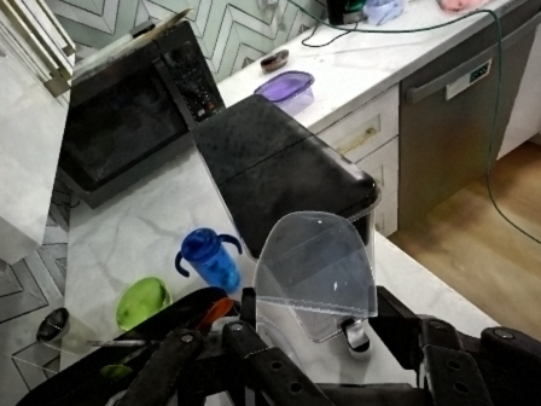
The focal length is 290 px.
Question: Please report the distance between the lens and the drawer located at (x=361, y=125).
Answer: Approx. 95.3 cm

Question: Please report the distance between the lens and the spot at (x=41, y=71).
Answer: Approx. 31.7 cm

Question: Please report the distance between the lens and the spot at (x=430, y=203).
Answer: Approx. 146.7 cm

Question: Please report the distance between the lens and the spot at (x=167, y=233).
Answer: Approx. 68.5 cm

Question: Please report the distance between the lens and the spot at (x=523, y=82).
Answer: Approx. 131.6 cm

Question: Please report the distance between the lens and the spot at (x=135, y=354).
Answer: Approx. 35.0 cm

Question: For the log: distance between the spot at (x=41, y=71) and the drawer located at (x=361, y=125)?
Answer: Approx. 85.0 cm

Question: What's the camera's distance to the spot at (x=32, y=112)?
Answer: Approx. 22.3 cm

